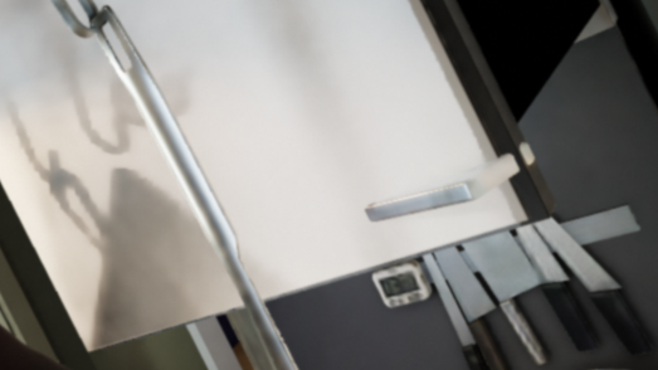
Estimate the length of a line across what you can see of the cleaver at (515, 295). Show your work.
True size ~ 7.6 cm
Endpoints: (500, 305), (542, 279)
Size in pixels = sqrt((542 - 500)**2 + (305 - 279)**2) = 49 px
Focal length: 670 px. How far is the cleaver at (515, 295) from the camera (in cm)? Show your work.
Depth = focal length * true size / size in pixels = 670 * 7.6 / 49 = 103.9 cm
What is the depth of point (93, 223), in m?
0.44
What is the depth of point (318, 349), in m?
1.20
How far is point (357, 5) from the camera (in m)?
0.32
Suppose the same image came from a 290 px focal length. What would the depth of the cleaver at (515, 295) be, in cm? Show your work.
Depth = focal length * true size / size in pixels = 290 * 7.6 / 49 = 45.0 cm
